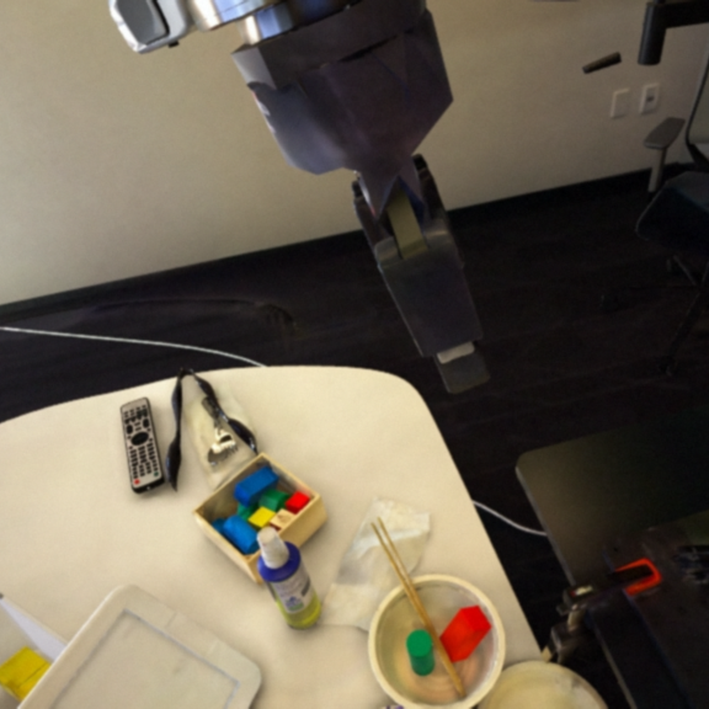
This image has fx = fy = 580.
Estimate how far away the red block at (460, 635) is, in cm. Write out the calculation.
Real size ≈ 6.5 cm
Endpoints: (446, 654), (482, 610)
Size in the image = √((482 − 446)² + (654 − 610)²) = 57 px
Distance from the camera = focal length × real size ÷ size in the image = 580 × 6.5 ÷ 57 = 66.1 cm
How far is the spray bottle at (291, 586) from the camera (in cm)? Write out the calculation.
Real size ≈ 4.7 cm
Endpoints: (272, 596), (310, 578)
Size in the image = √((310 − 272)² + (596 − 578)²) = 42 px
Distance from the camera = focal length × real size ÷ size in the image = 580 × 4.7 ÷ 42 = 64.9 cm
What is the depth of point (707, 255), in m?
1.75
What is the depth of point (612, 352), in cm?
212.7
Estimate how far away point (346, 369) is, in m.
1.08
